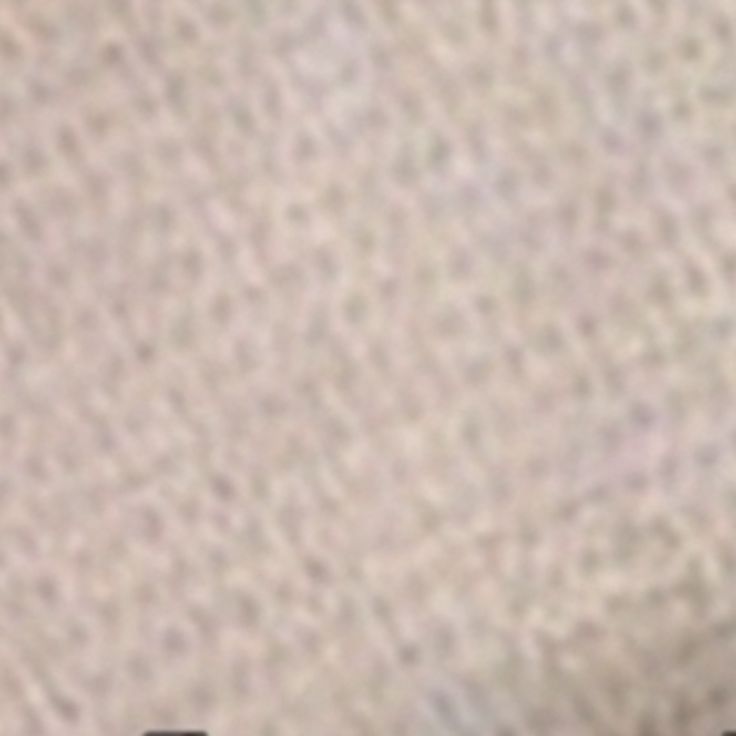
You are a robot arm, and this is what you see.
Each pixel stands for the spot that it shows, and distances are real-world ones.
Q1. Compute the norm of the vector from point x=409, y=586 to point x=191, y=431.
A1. Approximately 54 millimetres.

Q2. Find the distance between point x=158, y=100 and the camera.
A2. Approximately 224 millimetres.

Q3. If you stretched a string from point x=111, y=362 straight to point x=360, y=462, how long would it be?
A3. Approximately 54 millimetres.

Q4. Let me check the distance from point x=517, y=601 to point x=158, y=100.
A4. Approximately 126 millimetres.

